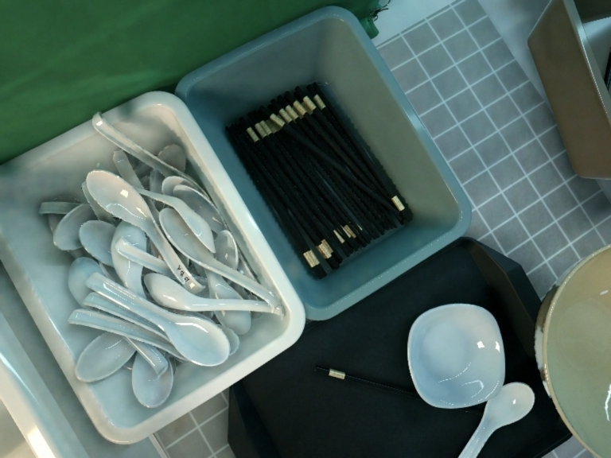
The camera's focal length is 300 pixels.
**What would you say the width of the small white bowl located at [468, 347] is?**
Something like 128 mm.

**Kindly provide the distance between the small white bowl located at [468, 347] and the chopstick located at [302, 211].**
Somewhere around 292 mm.

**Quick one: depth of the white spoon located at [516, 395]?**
Looks like 388 mm.

